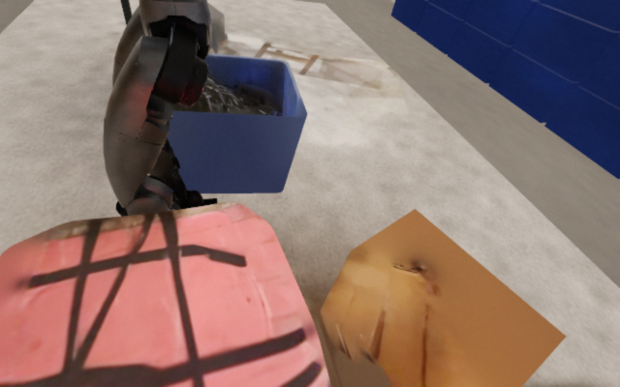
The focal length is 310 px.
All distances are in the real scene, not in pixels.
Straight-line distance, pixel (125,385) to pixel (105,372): two centimetres.
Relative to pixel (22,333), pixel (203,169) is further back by eighty-three centimetres.
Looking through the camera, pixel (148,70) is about forty-seven centimetres away.
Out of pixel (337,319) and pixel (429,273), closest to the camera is pixel (337,319).
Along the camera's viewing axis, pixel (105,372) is twenty-seven centimetres out.
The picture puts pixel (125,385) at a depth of twenty-seven centimetres.
